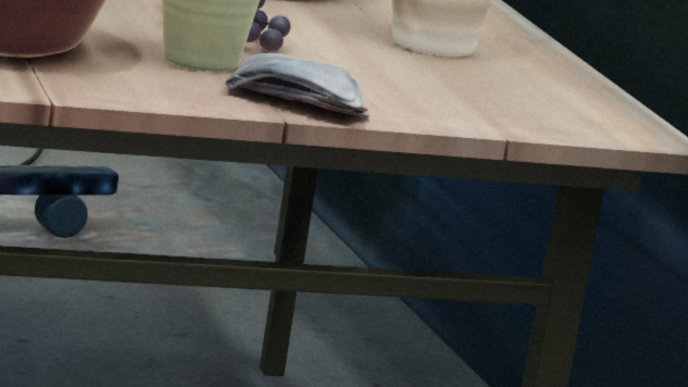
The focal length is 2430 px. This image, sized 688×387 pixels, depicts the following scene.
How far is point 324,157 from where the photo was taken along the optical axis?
5.190 feet

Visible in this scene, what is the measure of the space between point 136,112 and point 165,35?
143mm

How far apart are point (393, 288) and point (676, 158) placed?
209 mm

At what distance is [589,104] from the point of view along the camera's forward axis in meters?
1.700

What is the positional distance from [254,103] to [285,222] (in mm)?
771

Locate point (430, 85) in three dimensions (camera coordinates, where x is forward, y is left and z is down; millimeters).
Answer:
(1685, -60, -75)

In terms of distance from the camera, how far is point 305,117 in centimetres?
154.5

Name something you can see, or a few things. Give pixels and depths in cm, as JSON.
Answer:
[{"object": "light green cup", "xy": [209, 16], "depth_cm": 160.3}, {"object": "folded cloth", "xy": [323, 82], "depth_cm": 153.8}]

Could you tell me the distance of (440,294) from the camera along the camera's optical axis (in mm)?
1648

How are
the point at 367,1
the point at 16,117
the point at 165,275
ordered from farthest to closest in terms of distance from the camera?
the point at 367,1
the point at 165,275
the point at 16,117

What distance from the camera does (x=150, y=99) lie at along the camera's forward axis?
5.021ft

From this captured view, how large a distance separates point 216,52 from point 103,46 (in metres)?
0.086

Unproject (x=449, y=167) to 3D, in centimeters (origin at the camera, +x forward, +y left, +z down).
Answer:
(160.8, -7.0, -1.7)

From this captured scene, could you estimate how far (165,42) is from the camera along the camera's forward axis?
162.9 cm

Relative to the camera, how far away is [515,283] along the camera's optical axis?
1661mm

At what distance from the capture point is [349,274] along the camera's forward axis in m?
1.626

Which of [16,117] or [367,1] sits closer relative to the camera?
[16,117]

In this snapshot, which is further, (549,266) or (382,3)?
(382,3)
